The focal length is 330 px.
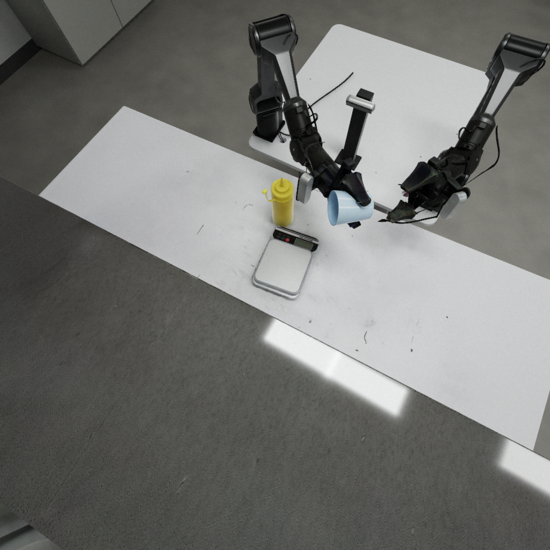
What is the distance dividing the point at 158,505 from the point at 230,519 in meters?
0.155

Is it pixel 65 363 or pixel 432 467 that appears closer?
pixel 432 467

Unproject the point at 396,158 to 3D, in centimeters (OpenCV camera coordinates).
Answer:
(41.1, -39.3, 110.0)

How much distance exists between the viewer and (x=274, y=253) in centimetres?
94.6

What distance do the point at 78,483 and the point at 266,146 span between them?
1.069 meters

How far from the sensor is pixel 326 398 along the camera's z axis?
0.750 metres

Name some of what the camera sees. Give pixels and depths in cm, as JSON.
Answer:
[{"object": "yellow squeeze bottle", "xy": [279, 211], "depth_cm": 93.2}, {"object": "silver electronic scale", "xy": [286, 243], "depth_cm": 95.6}, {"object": "light blue cup", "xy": [345, 210], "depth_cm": 66.8}]

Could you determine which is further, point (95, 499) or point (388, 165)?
point (388, 165)

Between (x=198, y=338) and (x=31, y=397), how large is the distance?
0.410 metres

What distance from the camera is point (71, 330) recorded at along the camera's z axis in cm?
82.5

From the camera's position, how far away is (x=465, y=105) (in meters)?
1.173

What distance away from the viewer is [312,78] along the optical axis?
4.073 ft

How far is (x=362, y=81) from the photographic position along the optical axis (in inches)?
48.35

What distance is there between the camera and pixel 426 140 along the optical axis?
1123mm

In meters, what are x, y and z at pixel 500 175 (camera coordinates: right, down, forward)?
(1.342, -0.589, 1.936)

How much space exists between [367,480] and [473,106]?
4.131ft

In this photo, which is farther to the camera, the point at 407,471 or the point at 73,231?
the point at 73,231

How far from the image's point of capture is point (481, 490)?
678 mm
